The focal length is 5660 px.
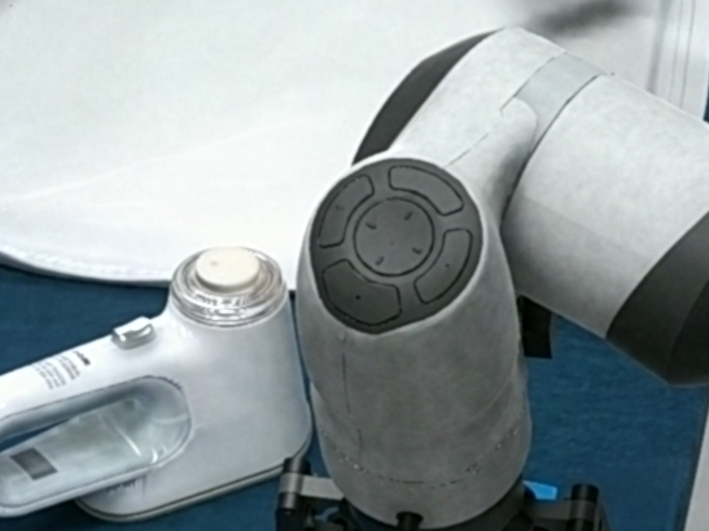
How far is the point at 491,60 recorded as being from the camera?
2.269m

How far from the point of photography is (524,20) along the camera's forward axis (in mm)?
3035

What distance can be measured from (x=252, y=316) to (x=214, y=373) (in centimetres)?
3.5

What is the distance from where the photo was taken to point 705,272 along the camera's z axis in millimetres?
2219

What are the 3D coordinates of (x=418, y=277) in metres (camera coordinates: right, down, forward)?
(0.025, 0.005, 2.197)

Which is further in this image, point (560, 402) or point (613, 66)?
point (613, 66)

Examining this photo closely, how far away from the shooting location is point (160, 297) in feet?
9.381

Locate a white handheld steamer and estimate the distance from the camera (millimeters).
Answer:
(135, 438), 2714 millimeters

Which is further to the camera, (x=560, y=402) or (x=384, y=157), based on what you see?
(x=560, y=402)

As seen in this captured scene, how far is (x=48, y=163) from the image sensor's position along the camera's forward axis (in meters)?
2.922

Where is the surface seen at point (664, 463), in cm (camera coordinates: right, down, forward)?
(15.1, 9.6, 274.9)

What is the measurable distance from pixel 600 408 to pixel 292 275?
181 millimetres

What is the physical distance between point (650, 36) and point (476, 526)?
0.710 meters

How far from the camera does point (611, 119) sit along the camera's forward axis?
7.386 ft

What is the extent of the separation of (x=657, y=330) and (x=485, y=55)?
13.4cm

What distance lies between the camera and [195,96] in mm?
2969

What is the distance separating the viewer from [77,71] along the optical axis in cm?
300.3

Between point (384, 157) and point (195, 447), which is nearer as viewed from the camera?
point (384, 157)
